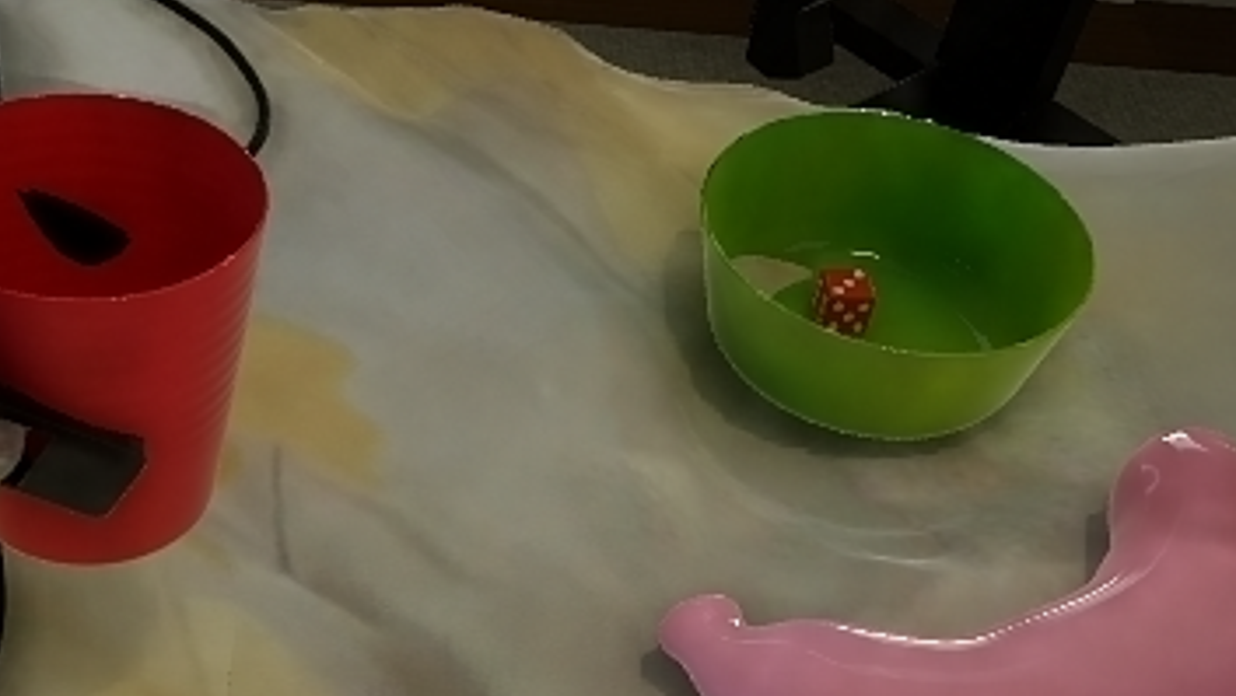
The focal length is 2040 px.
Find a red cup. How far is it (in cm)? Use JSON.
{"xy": [82, 361], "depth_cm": 40.4}
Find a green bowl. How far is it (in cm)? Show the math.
Pixel: (992, 295)
Edges: (704, 276), (1095, 276)
Size in pixels = 1095 - 704 = 391 px
Real size ~ 12.0 cm
Distance from the camera = focal length * real size / size in pixels = 2040 * 12.0 / 391 = 62.6 cm
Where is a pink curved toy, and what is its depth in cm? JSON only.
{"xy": [1227, 613], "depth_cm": 48.6}
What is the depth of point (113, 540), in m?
0.448
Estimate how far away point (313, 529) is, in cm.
55.3
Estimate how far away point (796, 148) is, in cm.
66.0
